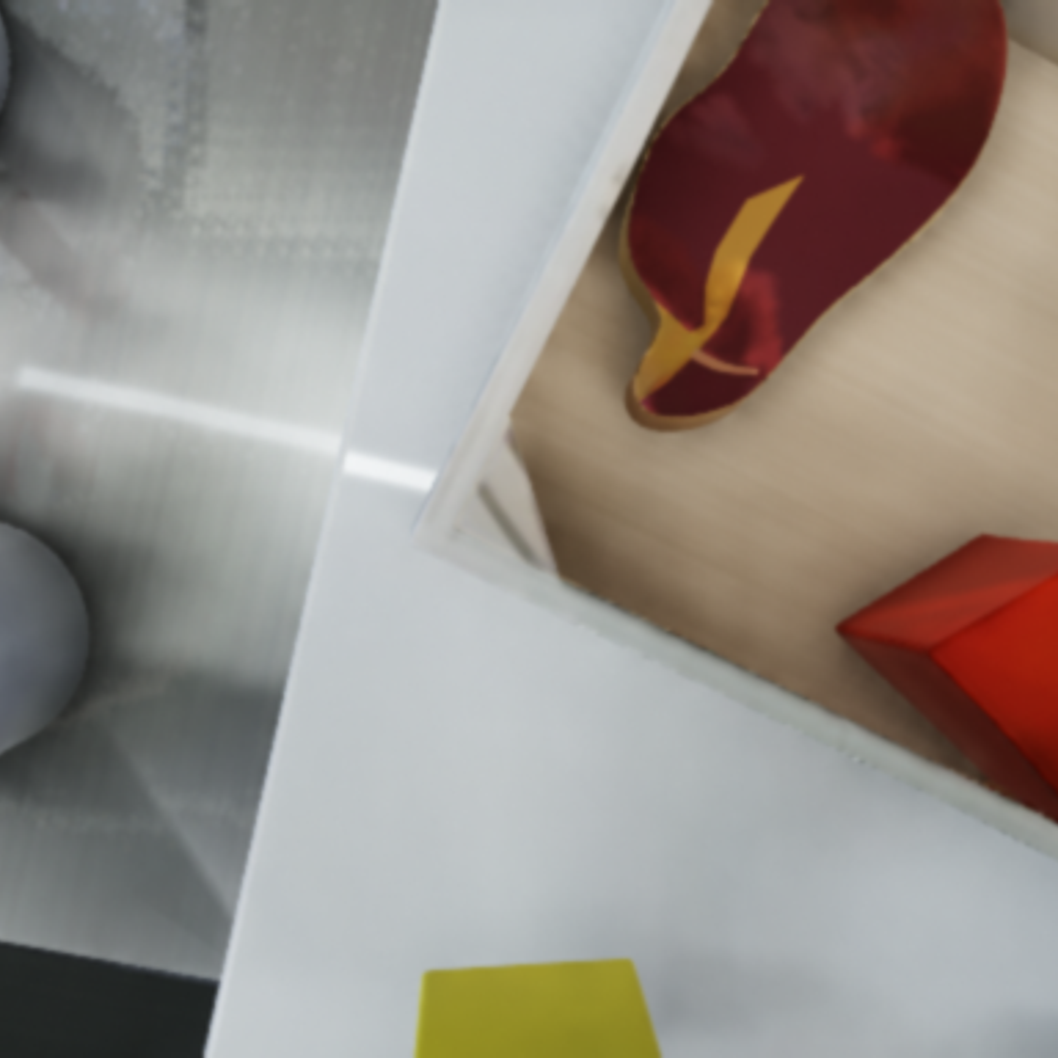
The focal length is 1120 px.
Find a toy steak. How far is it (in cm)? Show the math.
Pixel: (725, 235)
Endpoints: (687, 102), (883, 266)
Size in pixels = sqrt((883 - 687)^2 + (266 - 102)^2) = 256 px
True size ≈ 4.3 cm
Distance = focal length * true size / size in pixels = 1120 * 4.3 / 256 = 18.8 cm
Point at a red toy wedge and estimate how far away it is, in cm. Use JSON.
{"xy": [976, 626], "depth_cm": 16.6}
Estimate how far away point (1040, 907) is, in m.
0.213
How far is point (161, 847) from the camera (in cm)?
36.4
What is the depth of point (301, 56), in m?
0.360
